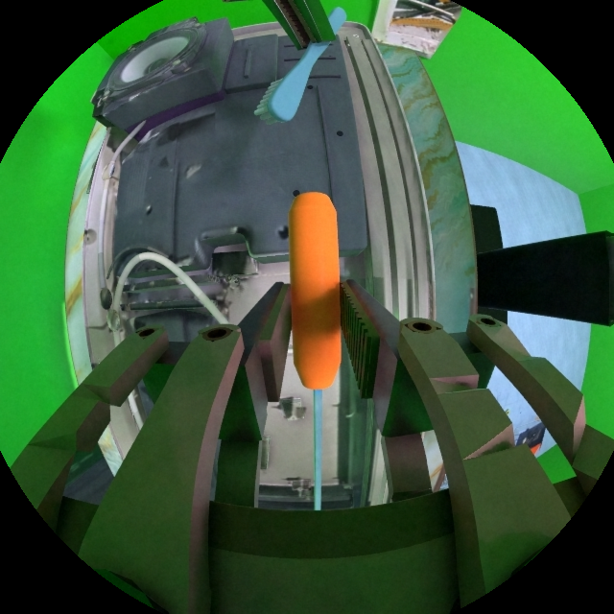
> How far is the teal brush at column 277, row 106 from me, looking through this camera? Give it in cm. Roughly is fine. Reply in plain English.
The camera is 8 centimetres from the teal brush at column 277, row 106.
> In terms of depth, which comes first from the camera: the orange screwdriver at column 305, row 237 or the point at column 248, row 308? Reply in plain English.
That's the orange screwdriver at column 305, row 237.
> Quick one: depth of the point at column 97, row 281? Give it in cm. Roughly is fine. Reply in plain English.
Maybe 20 centimetres.
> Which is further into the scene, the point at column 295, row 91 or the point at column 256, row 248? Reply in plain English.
Looks like the point at column 256, row 248.
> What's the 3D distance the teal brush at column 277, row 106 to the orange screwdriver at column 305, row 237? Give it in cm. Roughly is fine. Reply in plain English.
Approximately 7 centimetres.
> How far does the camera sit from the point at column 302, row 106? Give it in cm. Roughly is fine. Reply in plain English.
17 centimetres from the camera.
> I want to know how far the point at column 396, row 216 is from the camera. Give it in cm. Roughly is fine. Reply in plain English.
It's 18 centimetres away.
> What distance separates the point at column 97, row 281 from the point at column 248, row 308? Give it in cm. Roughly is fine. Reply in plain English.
Best guess: 20 centimetres.
